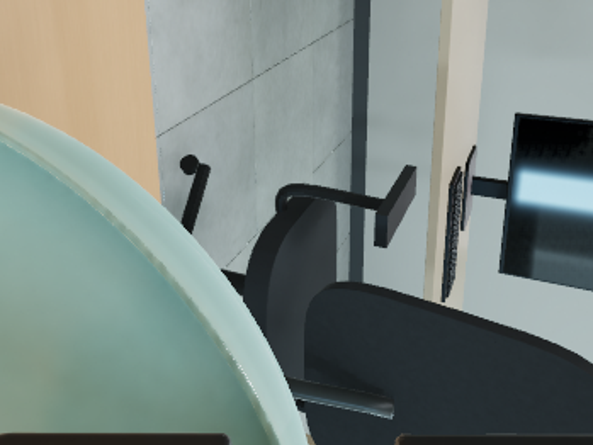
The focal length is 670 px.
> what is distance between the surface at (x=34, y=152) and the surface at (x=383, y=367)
123.9 cm.
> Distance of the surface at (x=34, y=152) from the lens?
11.7 cm.
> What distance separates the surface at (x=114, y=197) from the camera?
12.0 cm.
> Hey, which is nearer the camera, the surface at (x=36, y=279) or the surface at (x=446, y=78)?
The surface at (x=36, y=279).
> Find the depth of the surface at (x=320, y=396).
134.3 cm.
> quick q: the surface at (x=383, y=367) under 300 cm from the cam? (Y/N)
Y.
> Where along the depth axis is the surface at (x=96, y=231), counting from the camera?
14.7 cm.
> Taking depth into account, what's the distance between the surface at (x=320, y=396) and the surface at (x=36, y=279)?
122.5 cm.
